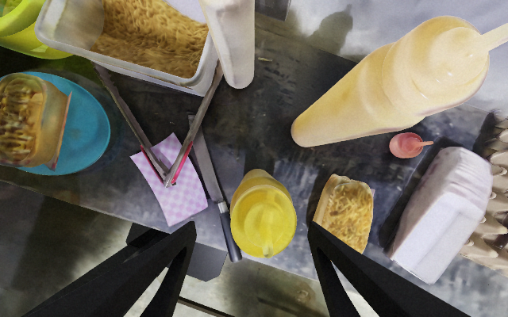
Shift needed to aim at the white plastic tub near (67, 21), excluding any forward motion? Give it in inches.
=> 12.1 in left and 8.2 in up
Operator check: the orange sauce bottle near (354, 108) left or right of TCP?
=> right
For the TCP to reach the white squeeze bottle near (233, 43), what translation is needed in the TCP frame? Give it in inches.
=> 1.0 in left, 6.1 in up and 6.1 in forward
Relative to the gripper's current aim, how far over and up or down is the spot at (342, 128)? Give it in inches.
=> 3.8 in right and 2.2 in up
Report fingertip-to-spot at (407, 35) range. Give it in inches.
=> ~6.3 in
